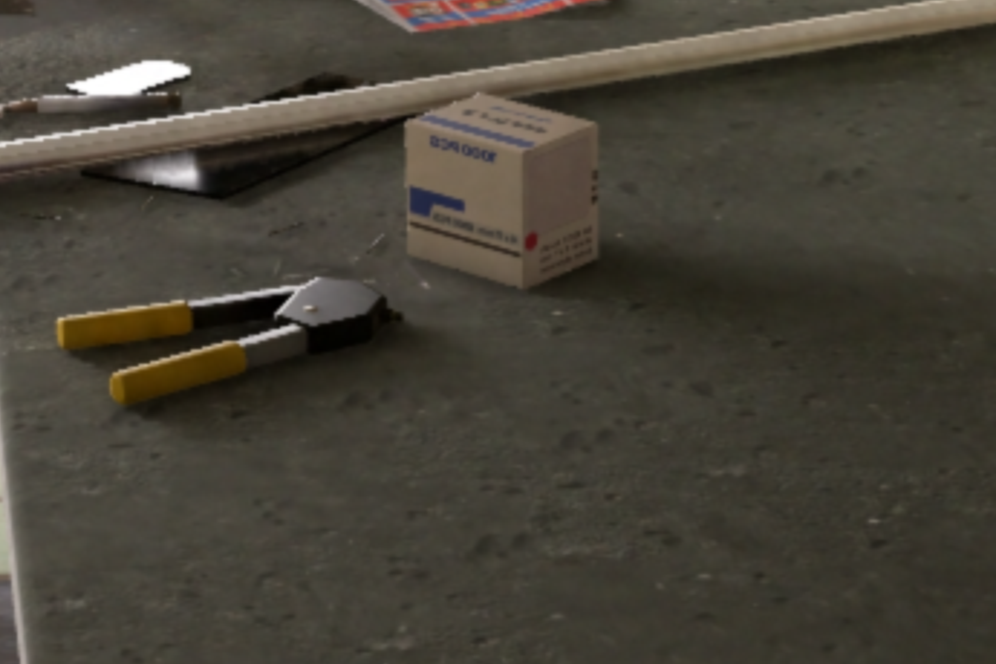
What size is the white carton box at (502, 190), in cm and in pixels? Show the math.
Real size ≈ 14.2 cm
Opposite edges: (407, 190), (596, 190)
Size in the image = 596 - 407 = 189 px
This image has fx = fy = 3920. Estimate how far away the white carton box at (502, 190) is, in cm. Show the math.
Distance = focal length * real size / size in the image = 3920 * 14.2 / 189 = 294.5 cm
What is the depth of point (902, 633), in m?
2.35
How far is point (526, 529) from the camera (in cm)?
251.2
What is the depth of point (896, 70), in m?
3.36
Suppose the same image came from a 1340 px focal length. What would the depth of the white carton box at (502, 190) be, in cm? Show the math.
Distance = focal length * real size / size in the image = 1340 * 14.2 / 189 = 100.7 cm
